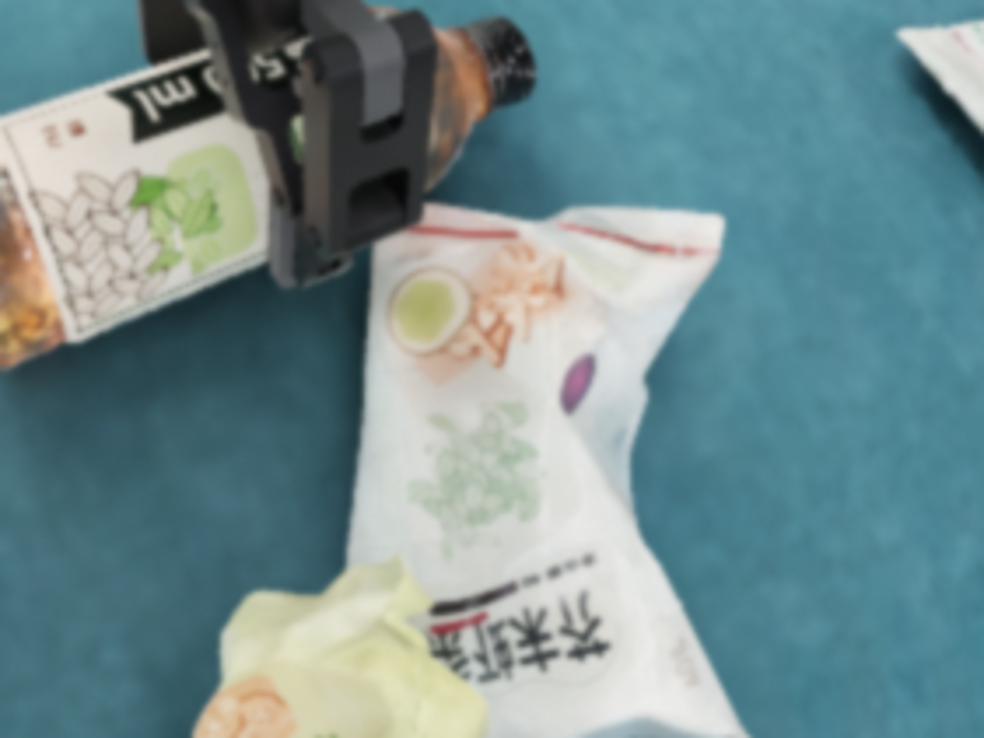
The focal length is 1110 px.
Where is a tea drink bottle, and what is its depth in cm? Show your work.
Pixel: (145, 145)
Endpoints: (62, 98), (144, 314)
Size in the image = sqrt((144 - 62)^2 + (314 - 98)^2) = 231 px
Physical size: about 6.4 cm
Distance = focal length * physical size / size in the image = 1110 * 6.4 / 231 = 30.8 cm
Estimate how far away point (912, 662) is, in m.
0.289
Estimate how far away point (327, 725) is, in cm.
20.8
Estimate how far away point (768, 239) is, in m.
0.371
